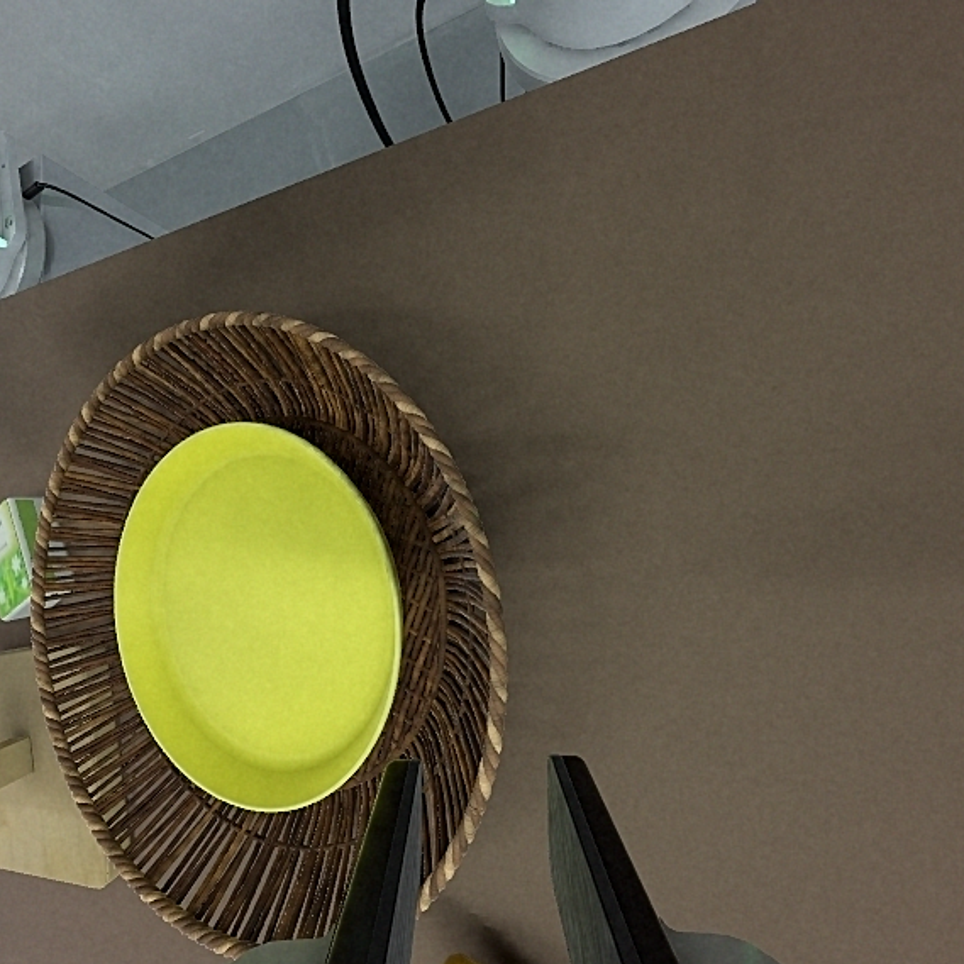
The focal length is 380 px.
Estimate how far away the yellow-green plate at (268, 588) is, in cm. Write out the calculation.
Actual size ≈ 18.8 cm
Opposite edges: (258, 423), (258, 811)
Size in the image = 811 - 423 = 388 px
Depth = focal length * actual size / size in the image = 380 * 18.8 / 388 = 18.4 cm
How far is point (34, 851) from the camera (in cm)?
27.1
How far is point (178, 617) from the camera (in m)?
0.224
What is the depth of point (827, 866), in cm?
13.0
